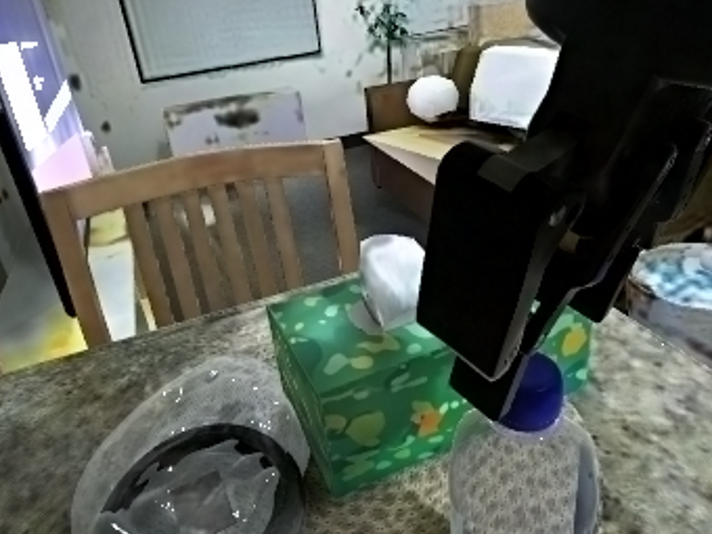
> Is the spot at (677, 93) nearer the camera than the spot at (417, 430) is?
Yep.
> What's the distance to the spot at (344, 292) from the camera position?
45.6 centimetres.
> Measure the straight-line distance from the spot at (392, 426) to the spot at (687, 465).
20.8 centimetres.
